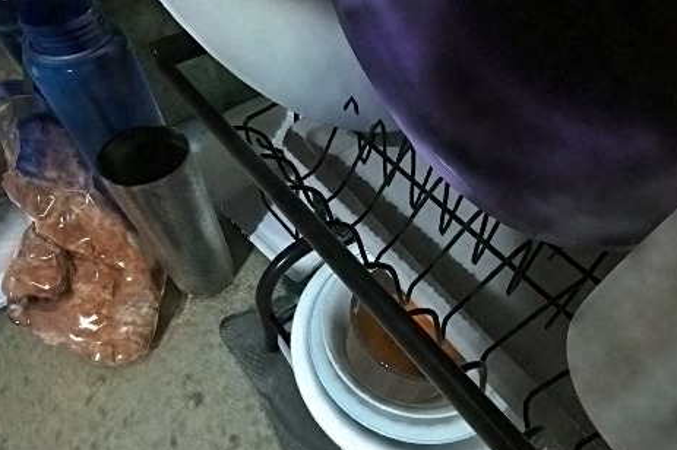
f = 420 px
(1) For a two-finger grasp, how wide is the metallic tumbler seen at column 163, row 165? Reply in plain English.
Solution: 7.6 cm, roughly.
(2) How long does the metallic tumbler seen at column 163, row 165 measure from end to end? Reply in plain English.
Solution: Approximately 18.8 cm.
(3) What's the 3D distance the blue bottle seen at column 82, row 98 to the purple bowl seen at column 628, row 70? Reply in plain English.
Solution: Estimated: 37.4 cm.
